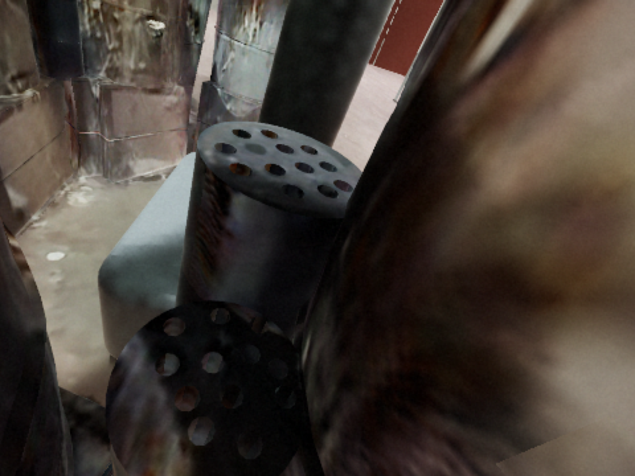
Question: Do you think the spot at pixel [199, 41] or the spot at pixel [265, 356] is closer to the camera?
Answer: The spot at pixel [265, 356].

Question: Does the black briquette located at [169, 409] appear closer to the camera than the spot at pixel [139, 288] in this picture?
Answer: Yes.

Question: Please tell me the depth of the spot at pixel [338, 120] as seen from the camera. In cm, please.
Answer: Around 46.1 cm.

Question: I want to know how far the spot at pixel [144, 77] is from the camera. In cm, please.
Answer: Around 85.0 cm.

Question: Distance from camera: which is greater, the spot at pixel [269, 458] or the spot at pixel [416, 164]?
Answer: The spot at pixel [269, 458].

Question: Any idea how far the black briquette located at [169, 409] is from the spot at pixel [199, 41]? In cm, please.
Answer: Around 156.8 cm.

